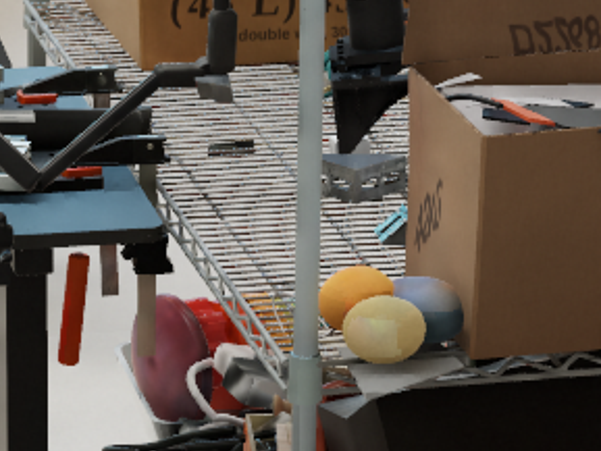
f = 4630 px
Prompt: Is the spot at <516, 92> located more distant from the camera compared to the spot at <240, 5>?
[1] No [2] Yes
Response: 1

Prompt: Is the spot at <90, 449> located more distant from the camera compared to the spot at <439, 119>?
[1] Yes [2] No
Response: 1

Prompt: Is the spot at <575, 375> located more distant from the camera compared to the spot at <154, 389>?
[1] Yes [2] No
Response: 2

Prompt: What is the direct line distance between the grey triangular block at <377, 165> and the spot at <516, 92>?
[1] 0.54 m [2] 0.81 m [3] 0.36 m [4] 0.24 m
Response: 3

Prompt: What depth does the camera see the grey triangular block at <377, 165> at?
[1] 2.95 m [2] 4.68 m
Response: 2

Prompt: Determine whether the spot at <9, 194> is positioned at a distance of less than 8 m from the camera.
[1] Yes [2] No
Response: 1

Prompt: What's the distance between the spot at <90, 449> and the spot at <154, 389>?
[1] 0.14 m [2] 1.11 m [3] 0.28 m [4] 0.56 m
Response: 4

